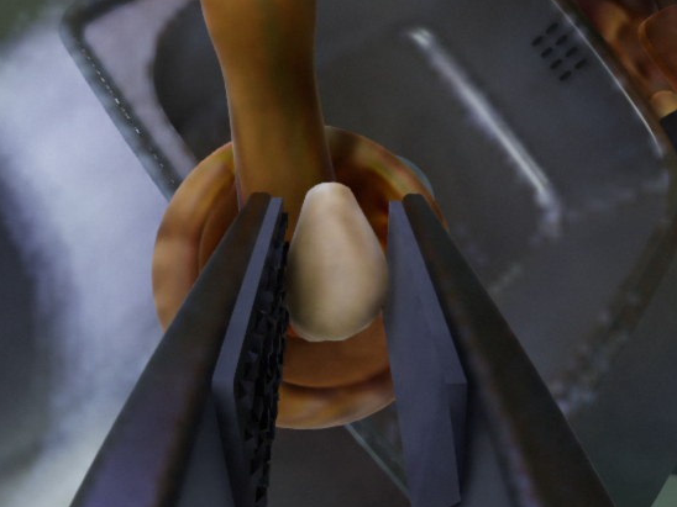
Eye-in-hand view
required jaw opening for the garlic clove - 17 mm
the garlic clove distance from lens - 77 mm
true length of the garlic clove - 27 mm
